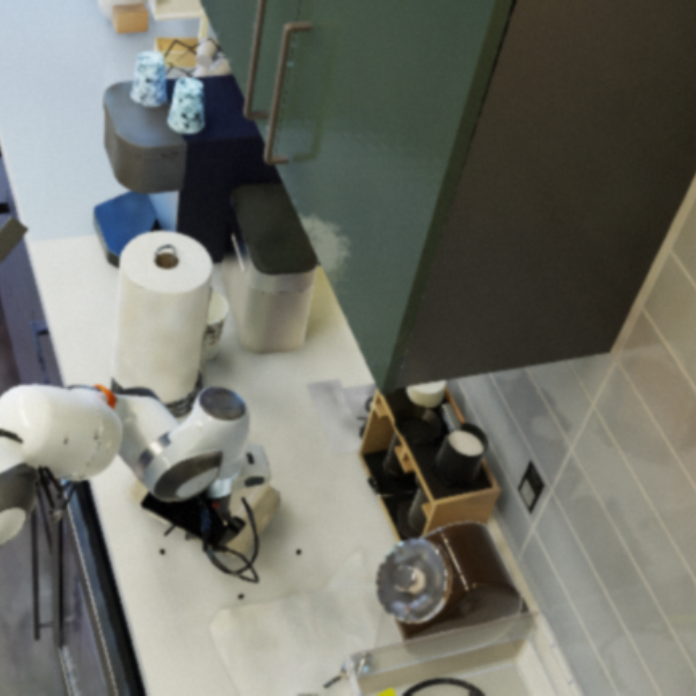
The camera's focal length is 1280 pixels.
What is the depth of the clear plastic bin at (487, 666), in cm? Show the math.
Real size ≈ 32.7 cm
Opposite edges: (356, 653), (563, 653)
Apparent size = 563 − 356 = 207 px
Distance from the camera = focal length × real size / apparent size = 1280 × 32.7 / 207 = 202.2 cm
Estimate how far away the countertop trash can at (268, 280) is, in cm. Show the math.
Real size ≈ 32.5 cm
Opposite edges: (260, 354), (279, 183)
Apparent size = √((279 − 260)² + (354 − 183)²) = 172 px
Distance from the camera = focal length × real size / apparent size = 1280 × 32.5 / 172 = 241.9 cm
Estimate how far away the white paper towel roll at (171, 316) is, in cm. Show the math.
Real size ≈ 15.1 cm
Opposite edges: (116, 315), (207, 318)
Apparent size = √((207 − 116)² + (318 − 315)²) = 91 px
Distance from the camera = focal length × real size / apparent size = 1280 × 15.1 / 91 = 212.4 cm
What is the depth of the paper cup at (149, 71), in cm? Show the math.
Real size ≈ 9.7 cm
Opposite edges: (149, 51), (149, 105)
Apparent size = 105 − 51 = 54 px
Distance from the camera = focal length × real size / apparent size = 1280 × 9.7 / 54 = 229.9 cm
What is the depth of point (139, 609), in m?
2.020
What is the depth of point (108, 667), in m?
2.014
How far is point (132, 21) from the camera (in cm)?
300.9
